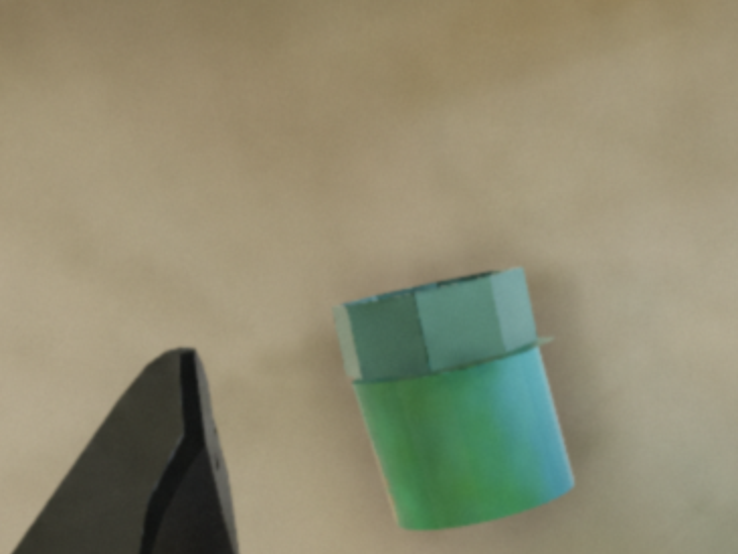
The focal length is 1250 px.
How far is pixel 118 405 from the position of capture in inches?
4.53

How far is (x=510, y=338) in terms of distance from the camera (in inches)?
6.70

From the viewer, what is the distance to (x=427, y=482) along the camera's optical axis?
0.555 feet

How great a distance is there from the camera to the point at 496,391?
0.554 ft

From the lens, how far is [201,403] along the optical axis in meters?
0.115

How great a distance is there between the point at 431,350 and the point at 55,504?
69mm

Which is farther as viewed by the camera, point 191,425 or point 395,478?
point 395,478

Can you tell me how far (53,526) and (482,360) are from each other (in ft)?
0.255

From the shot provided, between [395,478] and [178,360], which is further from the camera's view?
[395,478]

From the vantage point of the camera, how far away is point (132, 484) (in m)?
0.107

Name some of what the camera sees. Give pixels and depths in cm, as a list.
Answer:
- small jar [476, 455]: 16.8 cm

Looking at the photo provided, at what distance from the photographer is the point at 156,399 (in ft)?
0.377

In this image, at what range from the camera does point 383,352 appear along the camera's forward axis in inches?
6.67

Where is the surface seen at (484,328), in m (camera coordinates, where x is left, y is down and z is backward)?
(-0.016, 0.007, -0.168)

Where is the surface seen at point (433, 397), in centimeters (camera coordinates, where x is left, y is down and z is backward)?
(-0.9, 1.6, -16.8)

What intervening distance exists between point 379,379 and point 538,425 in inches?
0.92
